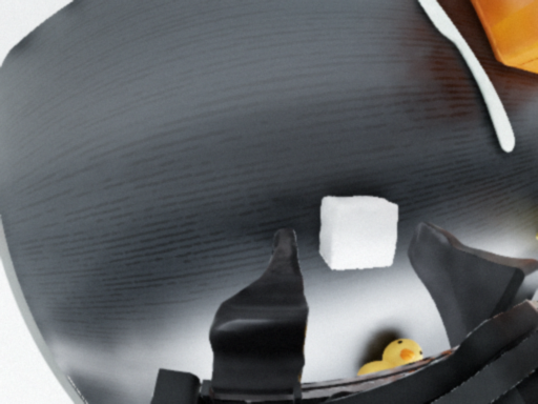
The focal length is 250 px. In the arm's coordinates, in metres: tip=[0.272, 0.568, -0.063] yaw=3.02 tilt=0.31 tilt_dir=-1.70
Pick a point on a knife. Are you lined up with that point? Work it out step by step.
Knife: pixel (438, 15)
Where the gripper would land: (344, 236)
Offset right in the picture ≈ 0.085 m
Offset up in the picture ≈ 0.157 m
Picture right, in the arm's axes = (cos(yaw), sin(yaw)) = (cos(3.02), sin(3.02)) = (-0.993, 0.121)
Picture up, in the arm's axes = (-sin(yaw), cos(yaw)) = (-0.121, -0.993)
Move = offset right × picture right + offset up × picture up = 0.085 × (-0.993, 0.121) + 0.157 × (-0.121, -0.993) = (-0.103, -0.146) m
Target = tip + move = (0.272, 0.568) + (-0.103, -0.146) = (0.169, 0.422) m
Distance to move = √((-0.103)² + (-0.146)²) = 0.179 m
Lined up (within 0.02 m)? 0.179 ≥ 0.02, so no
